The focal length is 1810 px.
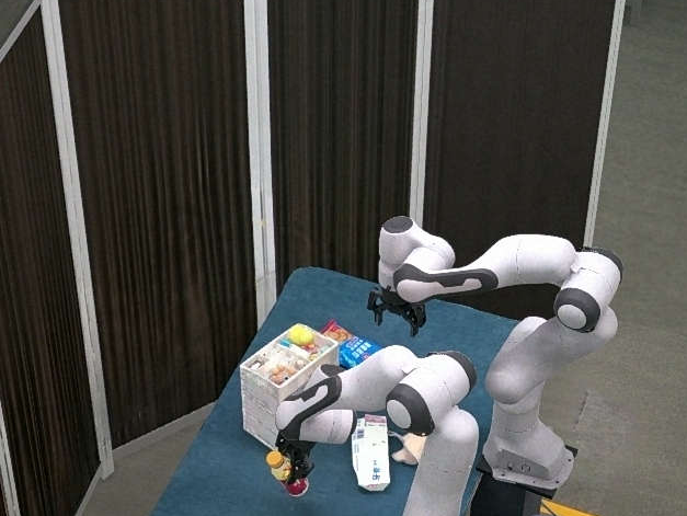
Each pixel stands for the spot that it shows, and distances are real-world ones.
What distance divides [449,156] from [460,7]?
1.757 feet

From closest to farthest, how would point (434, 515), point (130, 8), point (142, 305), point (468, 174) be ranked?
point (434, 515)
point (130, 8)
point (142, 305)
point (468, 174)

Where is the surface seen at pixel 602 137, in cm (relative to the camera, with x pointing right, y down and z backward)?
(74.6, -34.7, -522.3)

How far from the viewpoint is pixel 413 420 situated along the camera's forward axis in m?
3.679

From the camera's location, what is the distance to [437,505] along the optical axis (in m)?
3.835

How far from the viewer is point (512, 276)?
403.9cm

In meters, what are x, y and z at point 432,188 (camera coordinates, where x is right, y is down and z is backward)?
(0.269, -0.209, -5.486)

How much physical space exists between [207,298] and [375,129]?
2.248 feet

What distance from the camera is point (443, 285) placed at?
4.087 meters

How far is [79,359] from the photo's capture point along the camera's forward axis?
16.364 ft

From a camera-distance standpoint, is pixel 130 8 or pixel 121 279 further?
pixel 121 279

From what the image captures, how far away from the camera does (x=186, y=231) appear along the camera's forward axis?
4.999 meters

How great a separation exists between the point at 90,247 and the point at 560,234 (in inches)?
59.14

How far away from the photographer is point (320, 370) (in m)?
4.087

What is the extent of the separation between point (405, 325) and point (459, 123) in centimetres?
75.7

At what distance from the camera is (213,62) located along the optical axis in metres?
4.683

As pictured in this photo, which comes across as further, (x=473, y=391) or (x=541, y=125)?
(x=541, y=125)
